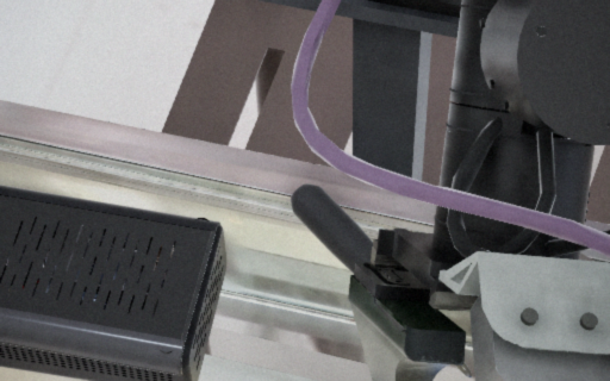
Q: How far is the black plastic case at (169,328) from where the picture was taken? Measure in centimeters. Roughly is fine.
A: 71 centimeters.
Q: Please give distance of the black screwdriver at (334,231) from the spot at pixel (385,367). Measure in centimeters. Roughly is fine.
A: Close to 19 centimeters.
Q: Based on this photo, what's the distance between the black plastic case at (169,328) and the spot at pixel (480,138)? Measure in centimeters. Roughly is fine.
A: It comes to 23 centimeters.
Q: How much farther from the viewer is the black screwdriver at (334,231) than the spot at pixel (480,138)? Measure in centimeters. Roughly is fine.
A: About 23 centimeters.
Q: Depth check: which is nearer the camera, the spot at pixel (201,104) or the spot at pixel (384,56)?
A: The spot at pixel (384,56) is nearer the lens.
